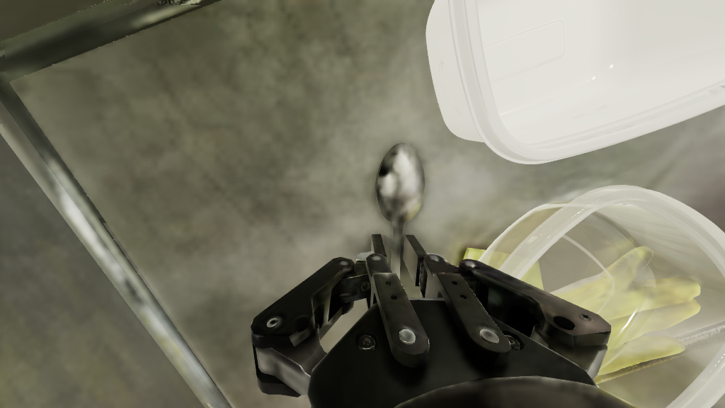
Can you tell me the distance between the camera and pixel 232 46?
13.1cm

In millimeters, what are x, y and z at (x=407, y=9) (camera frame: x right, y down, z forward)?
(28, -121, 133)

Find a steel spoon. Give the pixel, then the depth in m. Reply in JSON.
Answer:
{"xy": [393, 200], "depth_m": 0.153}

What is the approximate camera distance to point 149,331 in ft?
0.531

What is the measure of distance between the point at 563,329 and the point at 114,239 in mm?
263

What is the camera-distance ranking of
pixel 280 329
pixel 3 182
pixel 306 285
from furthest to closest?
pixel 3 182 > pixel 306 285 > pixel 280 329

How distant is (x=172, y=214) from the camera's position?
0.502 ft

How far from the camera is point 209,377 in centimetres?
18.6

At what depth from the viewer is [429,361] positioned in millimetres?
65

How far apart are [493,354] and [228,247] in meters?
0.172

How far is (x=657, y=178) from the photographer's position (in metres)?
0.176

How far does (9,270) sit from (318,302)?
16.8 cm

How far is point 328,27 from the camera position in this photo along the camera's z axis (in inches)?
5.20

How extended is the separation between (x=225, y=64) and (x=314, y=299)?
150mm

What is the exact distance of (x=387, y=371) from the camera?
0.204 feet

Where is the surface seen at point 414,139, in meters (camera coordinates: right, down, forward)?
(0.038, -0.046, 0.154)

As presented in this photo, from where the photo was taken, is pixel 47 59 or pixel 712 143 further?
pixel 712 143

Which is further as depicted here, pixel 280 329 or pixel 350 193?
pixel 350 193
